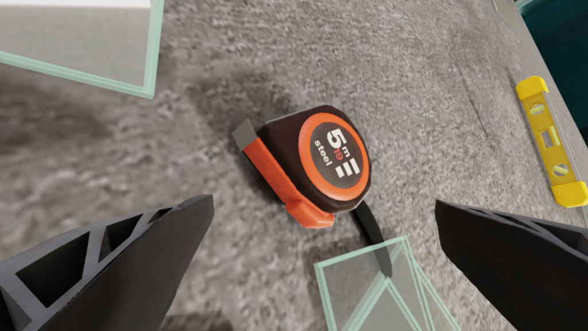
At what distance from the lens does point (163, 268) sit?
0.235ft

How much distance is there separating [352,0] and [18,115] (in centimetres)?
28.6

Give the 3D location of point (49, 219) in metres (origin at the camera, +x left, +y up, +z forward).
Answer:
(0.094, -0.021, 0.111)

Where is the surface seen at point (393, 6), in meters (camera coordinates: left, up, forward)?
(-0.119, 0.191, 0.347)

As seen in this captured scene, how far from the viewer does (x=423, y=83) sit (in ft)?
1.080

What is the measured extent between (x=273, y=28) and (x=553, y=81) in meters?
0.910

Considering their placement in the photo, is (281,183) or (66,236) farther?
(281,183)

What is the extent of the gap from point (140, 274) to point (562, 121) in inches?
36.39

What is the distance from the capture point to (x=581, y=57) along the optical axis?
4.436ft

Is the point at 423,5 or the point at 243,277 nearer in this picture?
the point at 243,277

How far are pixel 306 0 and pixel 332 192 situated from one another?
0.186m

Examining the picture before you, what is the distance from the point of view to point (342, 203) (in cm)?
15.0

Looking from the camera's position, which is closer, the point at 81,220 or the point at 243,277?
the point at 81,220

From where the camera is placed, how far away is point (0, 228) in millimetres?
103

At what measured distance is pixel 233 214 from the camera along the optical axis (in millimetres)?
154

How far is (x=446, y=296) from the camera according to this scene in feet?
0.771

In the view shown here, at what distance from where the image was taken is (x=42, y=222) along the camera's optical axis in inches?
4.32
